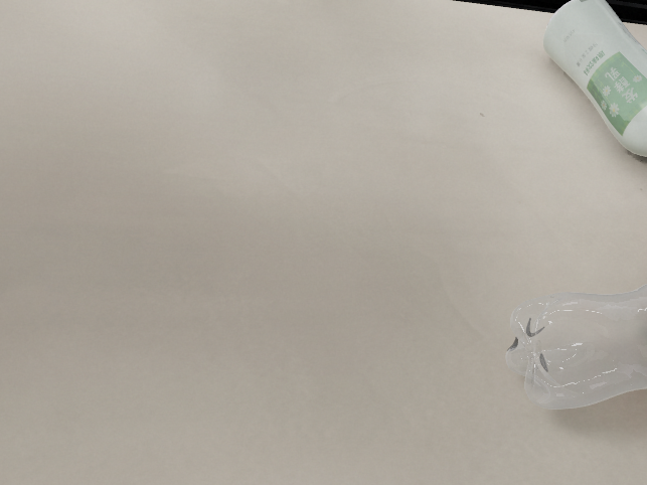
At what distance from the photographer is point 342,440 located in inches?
12.24

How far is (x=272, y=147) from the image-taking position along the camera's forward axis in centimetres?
42.7

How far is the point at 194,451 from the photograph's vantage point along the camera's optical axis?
297 mm

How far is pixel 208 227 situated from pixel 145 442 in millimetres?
128

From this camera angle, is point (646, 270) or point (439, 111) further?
point (439, 111)

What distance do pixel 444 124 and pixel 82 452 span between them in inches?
12.78

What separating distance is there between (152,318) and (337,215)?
128 mm

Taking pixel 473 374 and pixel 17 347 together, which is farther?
pixel 473 374

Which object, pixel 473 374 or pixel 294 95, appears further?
pixel 294 95

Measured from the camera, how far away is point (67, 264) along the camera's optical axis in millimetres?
347

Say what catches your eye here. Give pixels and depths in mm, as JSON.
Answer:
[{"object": "pale green bottle", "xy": [614, 66], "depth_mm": 477}, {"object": "clear bottle", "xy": [580, 336], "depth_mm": 298}]

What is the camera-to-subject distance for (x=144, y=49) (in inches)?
18.38

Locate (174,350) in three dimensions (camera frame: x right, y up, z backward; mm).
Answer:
(-73, -54, -326)

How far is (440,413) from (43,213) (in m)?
0.240

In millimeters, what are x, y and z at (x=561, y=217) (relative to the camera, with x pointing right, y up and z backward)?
(167, 17, -433)

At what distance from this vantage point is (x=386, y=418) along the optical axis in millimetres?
321

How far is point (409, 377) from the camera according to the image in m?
0.337

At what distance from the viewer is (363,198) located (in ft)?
1.353
